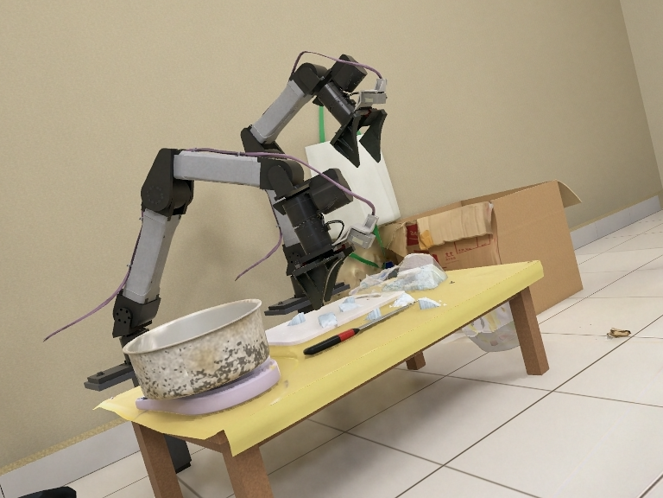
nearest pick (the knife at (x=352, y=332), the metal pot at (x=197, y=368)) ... The metal pot.
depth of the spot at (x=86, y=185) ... 144 centimetres.
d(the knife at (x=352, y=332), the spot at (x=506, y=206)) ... 84 centimetres.
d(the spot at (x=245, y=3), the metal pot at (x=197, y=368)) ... 134 centimetres.
